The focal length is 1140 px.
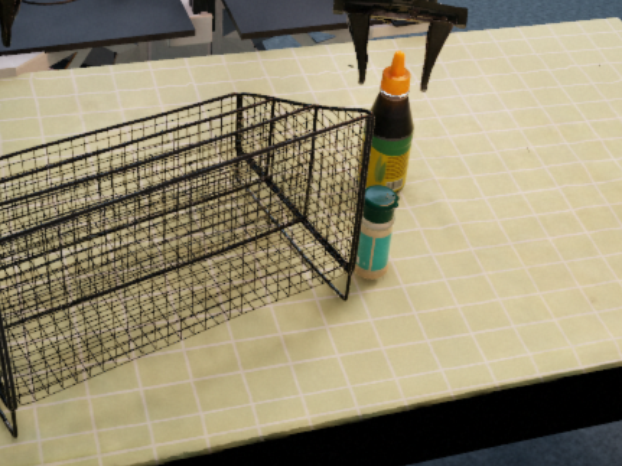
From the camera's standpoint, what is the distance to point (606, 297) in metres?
1.199

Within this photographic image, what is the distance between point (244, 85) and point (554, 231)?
43.4 centimetres

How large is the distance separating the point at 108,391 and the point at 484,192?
0.499 meters

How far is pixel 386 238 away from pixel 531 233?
7.98 inches

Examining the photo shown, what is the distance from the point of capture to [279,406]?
106.1 centimetres

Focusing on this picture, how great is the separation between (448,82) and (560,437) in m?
0.815

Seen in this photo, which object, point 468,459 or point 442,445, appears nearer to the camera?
point 442,445

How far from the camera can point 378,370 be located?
1.102 m

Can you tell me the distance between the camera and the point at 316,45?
62.22 inches

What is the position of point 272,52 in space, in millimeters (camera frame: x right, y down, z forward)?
(-51, -236, 1496)

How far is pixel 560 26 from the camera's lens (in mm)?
1604

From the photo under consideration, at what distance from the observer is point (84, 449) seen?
1012 mm

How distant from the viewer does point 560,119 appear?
143.3cm

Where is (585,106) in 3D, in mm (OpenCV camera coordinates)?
(357, -165, 1461)

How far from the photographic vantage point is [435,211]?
1.281 m

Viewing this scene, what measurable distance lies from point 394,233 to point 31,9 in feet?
1.923

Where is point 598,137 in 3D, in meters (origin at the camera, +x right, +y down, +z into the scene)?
(0.360, -0.120, 1.409)

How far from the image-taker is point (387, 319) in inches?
45.38

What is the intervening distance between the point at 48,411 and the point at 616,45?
0.955 meters
